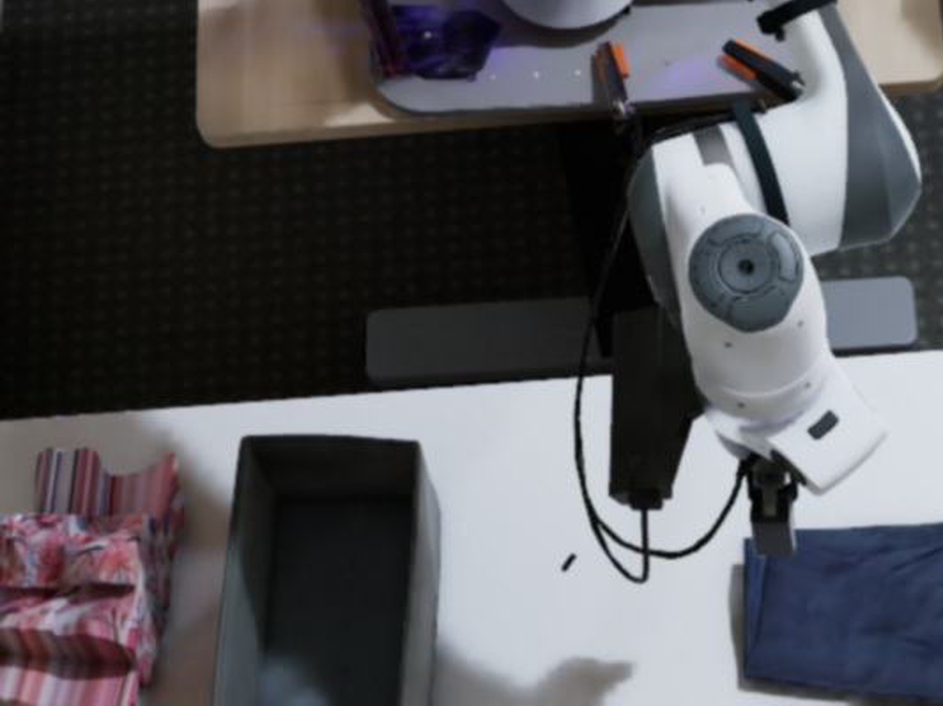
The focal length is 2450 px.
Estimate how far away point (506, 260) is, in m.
3.03
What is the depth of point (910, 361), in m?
2.06
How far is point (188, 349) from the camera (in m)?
3.02
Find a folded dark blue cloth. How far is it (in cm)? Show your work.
Pixel: (876, 627)
Edges: (912, 524), (912, 700)
Size in pixels = 700 − 524 = 176 px
Actual size ≈ 14.2 cm
Distance from the camera = focal length × actual size / size in pixels = 2450 × 14.2 / 176 = 197.7 cm
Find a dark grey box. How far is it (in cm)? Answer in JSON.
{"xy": [319, 602], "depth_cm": 201.8}
